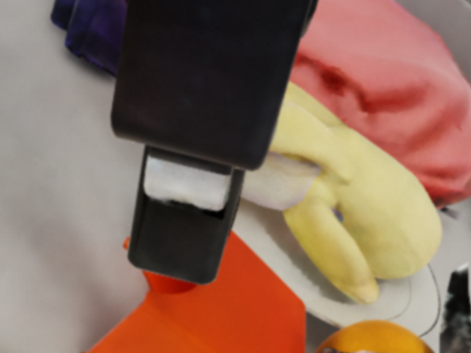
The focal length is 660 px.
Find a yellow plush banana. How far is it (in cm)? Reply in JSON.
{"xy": [320, 161], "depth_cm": 27.8}
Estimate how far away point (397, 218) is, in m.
0.298
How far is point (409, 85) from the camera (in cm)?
36.6
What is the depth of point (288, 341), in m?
0.230
